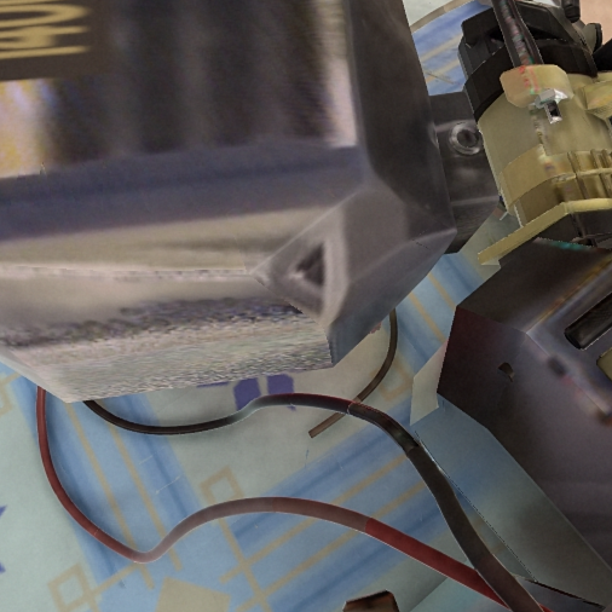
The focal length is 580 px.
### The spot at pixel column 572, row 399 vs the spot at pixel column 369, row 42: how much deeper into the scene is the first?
Approx. 24mm

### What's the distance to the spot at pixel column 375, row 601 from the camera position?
Approx. 119mm

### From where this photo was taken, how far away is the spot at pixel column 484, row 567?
Approx. 132mm

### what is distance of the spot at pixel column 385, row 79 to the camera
Approx. 160mm

